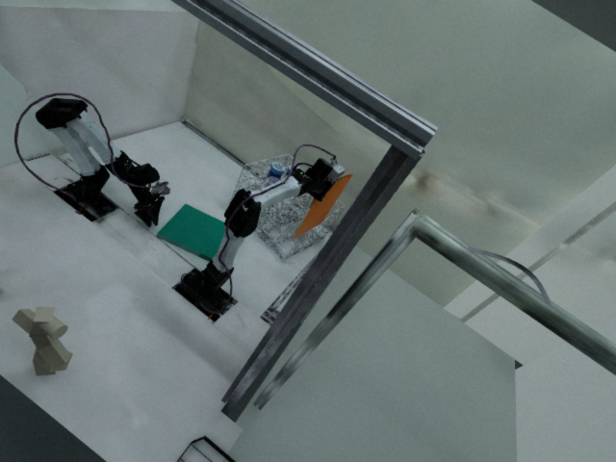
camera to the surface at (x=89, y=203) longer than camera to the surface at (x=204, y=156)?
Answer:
no
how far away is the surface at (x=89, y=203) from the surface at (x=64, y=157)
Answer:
1.0 ft
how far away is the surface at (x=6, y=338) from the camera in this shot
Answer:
3.2 ft
